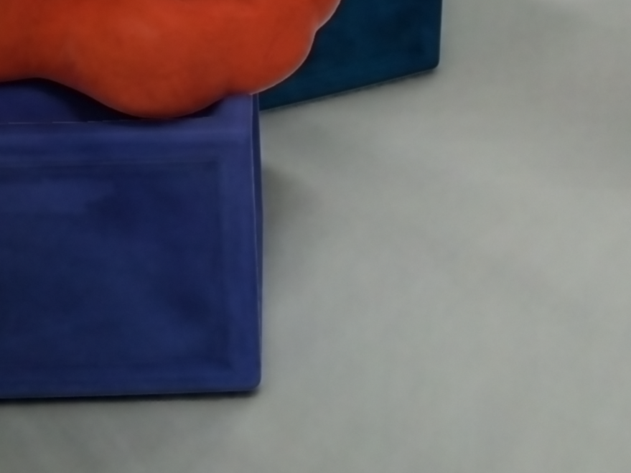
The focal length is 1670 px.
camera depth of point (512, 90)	14.7 in.
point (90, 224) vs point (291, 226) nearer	Point (90, 224).
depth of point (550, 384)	11.6 in.
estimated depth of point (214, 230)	10.7 in.
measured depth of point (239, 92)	10.6 in.
